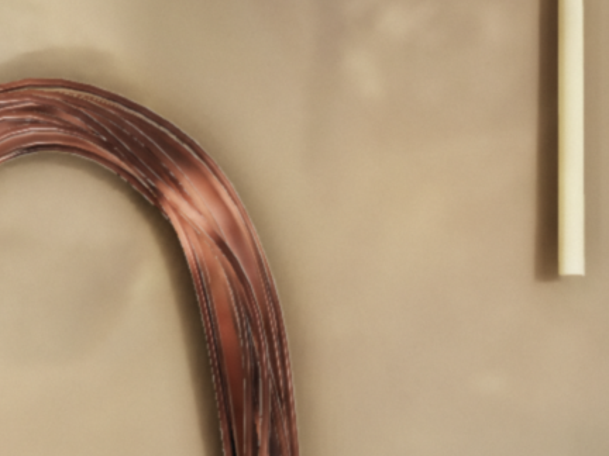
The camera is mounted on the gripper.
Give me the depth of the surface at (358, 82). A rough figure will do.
0.17 m
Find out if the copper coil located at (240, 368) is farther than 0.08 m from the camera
yes
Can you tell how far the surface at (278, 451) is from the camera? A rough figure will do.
0.15 m
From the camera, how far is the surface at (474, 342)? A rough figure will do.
0.16 m
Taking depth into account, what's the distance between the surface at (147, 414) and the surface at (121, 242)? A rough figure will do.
0.03 m
